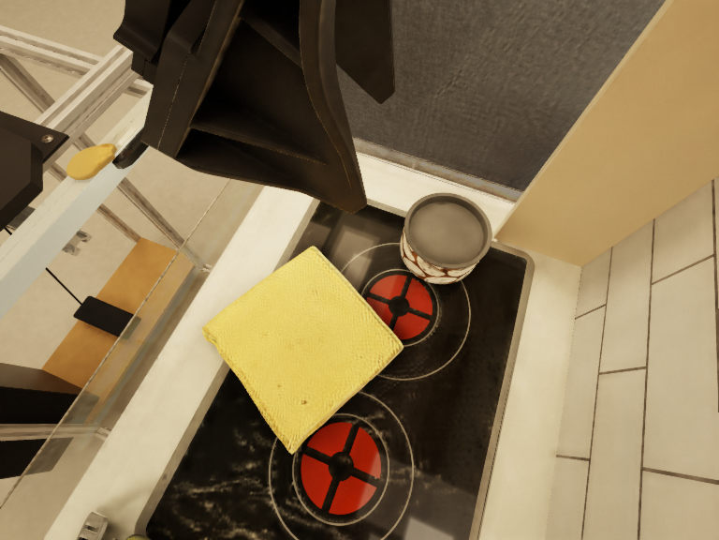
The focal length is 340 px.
Input: Please determine how far apart the spot at pixel 324,104 and the spot at pixel 534,380 are.
[1] 24cm [2] 5cm [3] 11cm [4] 49cm
Output: 1
Input: does the yellow cloth at 267,339 exceed 12cm in distance from the camera
[1] No [2] Yes
Output: 2
Input: In this image, is the round container at 447,252 over 60cm away from the camera?
[1] Yes [2] No
Output: 2
Input: ok so the spot at pixel 534,380 and the spot at pixel 704,35, which one is further away from the camera in this shot
[1] the spot at pixel 534,380 [2] the spot at pixel 704,35
Output: 1
Input: So how far is the round container at 447,252 from the yellow cloth at 267,339?
[1] 14cm [2] 8cm
Output: 1
Input: How far away does the spot at pixel 324,104 sit from the point where this was shot?
[1] 9cm [2] 5cm
Output: 1
